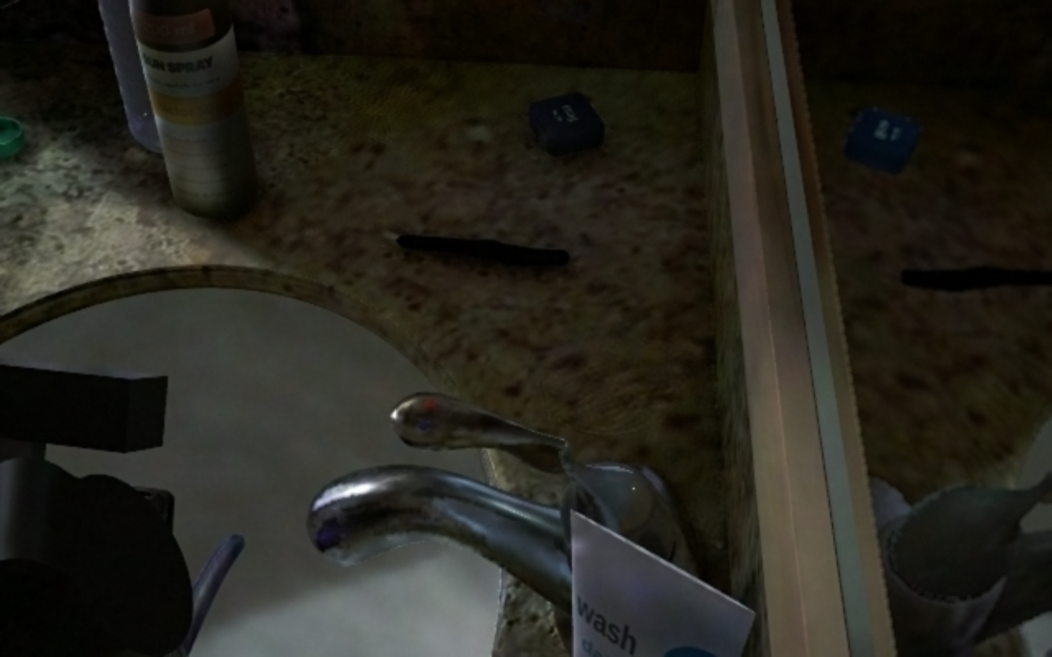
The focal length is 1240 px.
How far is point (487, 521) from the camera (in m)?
0.508
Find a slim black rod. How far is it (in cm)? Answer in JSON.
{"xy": [444, 245], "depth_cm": 72.4}
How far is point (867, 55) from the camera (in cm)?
42.0
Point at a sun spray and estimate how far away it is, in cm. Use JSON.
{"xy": [181, 38], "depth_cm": 65.8}
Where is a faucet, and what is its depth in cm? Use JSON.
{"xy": [395, 514], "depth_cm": 50.2}
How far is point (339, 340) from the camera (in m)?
0.751
